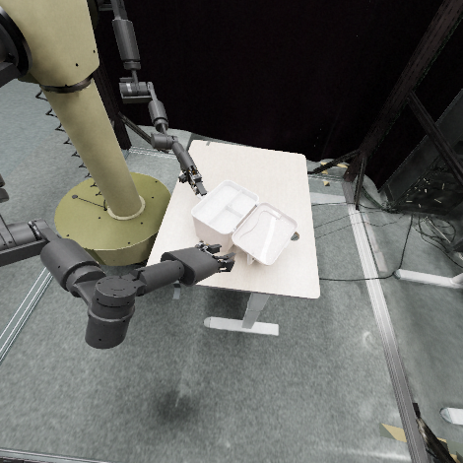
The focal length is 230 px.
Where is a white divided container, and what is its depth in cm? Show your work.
Location: (230, 206)
Edges: (210, 192), (241, 220)
Size in pixels = √((241 − 210)² + (220 − 192)²) = 42 px
True size ≈ 15.4 cm
Depth = focal length × true size / size in pixels = 230 × 15.4 / 42 = 84.3 cm
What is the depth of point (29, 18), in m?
0.516
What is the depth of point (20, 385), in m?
1.055
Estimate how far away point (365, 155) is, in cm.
182.7
